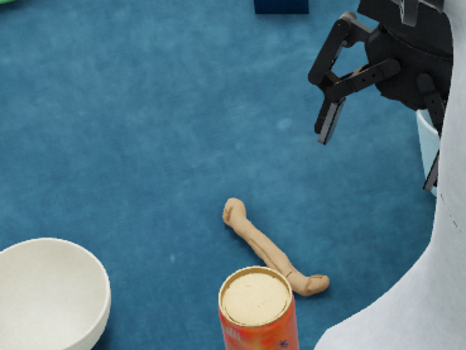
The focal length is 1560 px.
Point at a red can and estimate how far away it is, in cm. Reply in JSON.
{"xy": [273, 322], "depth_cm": 118.0}
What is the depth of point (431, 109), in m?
1.203
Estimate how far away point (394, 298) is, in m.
0.835
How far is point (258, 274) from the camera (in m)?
1.204
